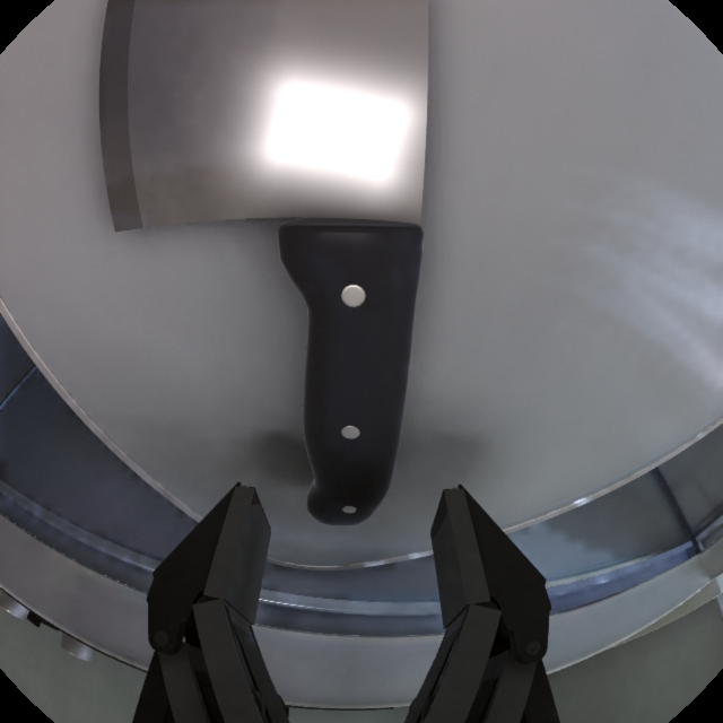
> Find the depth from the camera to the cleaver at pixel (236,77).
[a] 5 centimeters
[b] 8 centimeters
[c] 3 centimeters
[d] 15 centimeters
a
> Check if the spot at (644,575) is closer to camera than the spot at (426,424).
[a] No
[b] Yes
a
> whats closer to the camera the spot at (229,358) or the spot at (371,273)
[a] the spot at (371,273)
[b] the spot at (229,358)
a
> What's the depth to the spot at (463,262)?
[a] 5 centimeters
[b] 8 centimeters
b
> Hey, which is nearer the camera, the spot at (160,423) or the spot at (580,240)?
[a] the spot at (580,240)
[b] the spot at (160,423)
a
